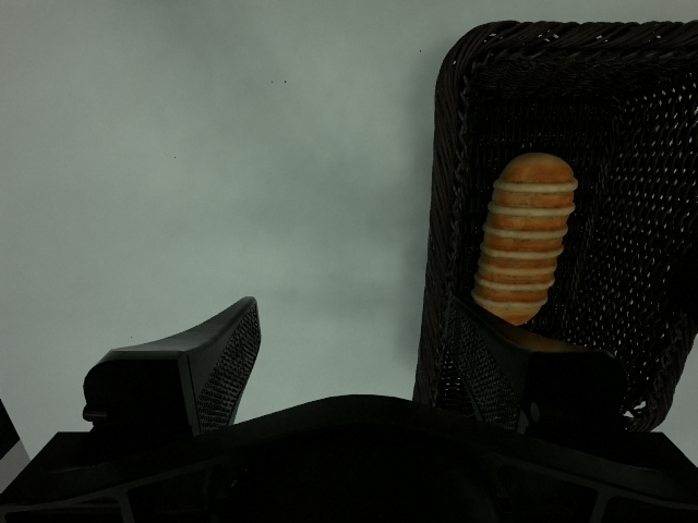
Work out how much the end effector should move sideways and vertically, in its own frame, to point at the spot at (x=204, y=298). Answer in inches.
5.6 inches left, then 3.4 inches down
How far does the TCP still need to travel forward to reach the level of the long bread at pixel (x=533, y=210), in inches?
5.5 inches
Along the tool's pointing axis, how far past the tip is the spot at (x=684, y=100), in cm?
13.3 centimeters
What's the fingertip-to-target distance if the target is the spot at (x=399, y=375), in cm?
27.3 centimeters
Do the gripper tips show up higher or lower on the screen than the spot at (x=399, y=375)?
higher
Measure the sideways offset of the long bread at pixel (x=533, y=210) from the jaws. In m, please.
0.136 meters right
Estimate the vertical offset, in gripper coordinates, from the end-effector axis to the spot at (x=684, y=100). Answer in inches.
3.6 inches up
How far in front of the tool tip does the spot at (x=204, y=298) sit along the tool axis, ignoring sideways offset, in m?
0.196 meters
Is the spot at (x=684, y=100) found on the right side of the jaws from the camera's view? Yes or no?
yes
